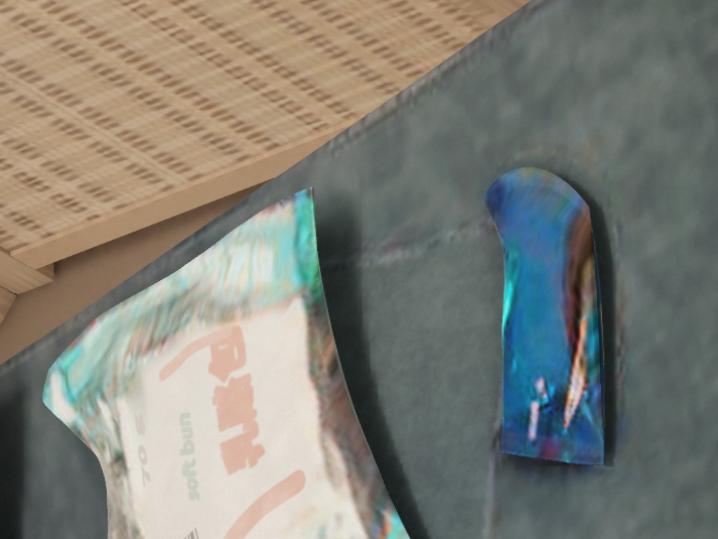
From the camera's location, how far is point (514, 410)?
1.686 meters

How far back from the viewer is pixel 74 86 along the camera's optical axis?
265.3cm

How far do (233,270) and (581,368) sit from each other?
0.653 ft

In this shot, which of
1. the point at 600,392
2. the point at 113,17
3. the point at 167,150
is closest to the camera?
the point at 600,392

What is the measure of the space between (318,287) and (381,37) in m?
0.890

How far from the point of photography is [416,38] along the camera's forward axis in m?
2.630

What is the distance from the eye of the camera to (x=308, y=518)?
170.2 cm

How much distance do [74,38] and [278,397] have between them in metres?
0.908

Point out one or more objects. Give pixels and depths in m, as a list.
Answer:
- blue snack bag (532, 243): 1.705 m

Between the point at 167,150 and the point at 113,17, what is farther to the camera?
the point at 167,150

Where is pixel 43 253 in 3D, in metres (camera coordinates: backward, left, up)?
(-2.873, 0.242, 0.012)

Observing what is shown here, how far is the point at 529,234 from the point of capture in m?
1.708

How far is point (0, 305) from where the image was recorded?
9.592 feet

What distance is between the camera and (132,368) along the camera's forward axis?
178.1cm

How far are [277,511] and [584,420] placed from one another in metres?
0.150

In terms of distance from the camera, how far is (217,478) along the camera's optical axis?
1723mm

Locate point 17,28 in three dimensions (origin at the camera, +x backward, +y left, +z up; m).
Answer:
(-2.576, 0.235, 0.166)
